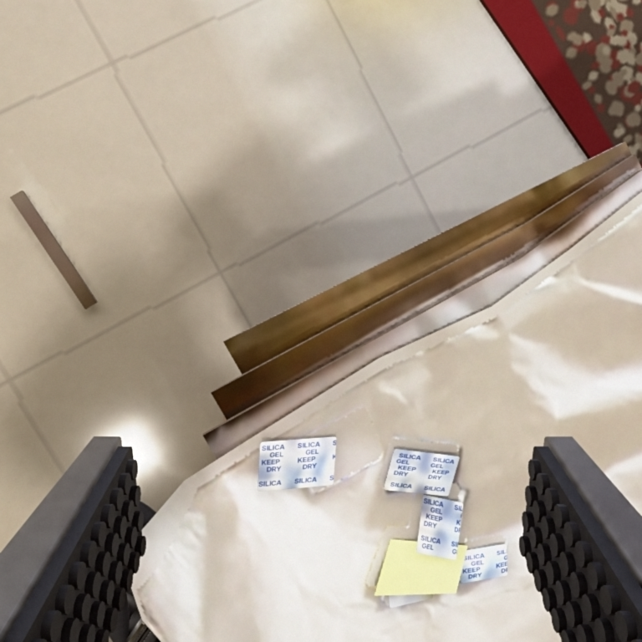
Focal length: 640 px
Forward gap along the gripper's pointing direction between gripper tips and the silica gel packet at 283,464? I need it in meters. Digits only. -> 0.222
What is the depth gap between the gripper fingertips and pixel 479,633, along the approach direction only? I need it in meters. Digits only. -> 0.217
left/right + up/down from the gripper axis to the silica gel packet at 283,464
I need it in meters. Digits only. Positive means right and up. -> (-0.023, -0.134)
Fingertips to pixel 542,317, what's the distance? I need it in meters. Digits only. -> 0.317
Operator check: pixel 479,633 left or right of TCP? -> right
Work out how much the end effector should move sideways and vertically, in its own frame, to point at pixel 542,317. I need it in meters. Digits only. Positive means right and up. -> (0.135, -0.065)
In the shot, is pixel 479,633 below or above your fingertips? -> below
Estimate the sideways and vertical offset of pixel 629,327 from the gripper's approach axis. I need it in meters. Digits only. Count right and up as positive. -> (0.195, -0.075)
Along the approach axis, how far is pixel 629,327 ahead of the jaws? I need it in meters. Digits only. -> 0.289
